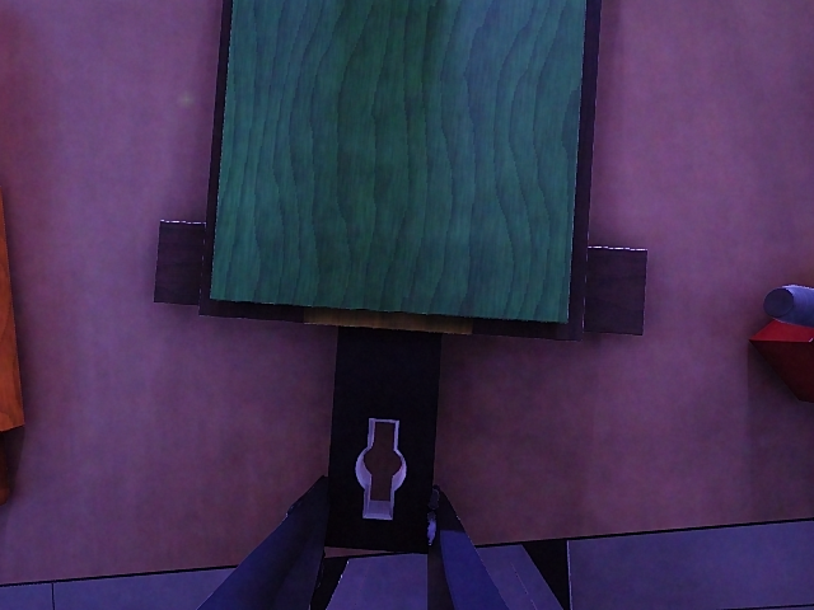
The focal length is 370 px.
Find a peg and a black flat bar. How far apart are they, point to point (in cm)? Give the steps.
Peg: pixel (785, 305), depth ~ 9.5 cm
Black flat bar: pixel (403, 389), depth ~ 9.1 cm
Difference in the image plane ~ 10.0 cm
Depth difference = 9.5 - 9.1 = 0.4 cm
Straight-line distance = sqrt(difference in the image plane**2 + depth difference**2) = sqrt(10.0**2 + 0.4**2) = 10.0 cm
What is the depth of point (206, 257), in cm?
8.7
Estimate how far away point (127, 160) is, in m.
0.13
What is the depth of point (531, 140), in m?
0.08
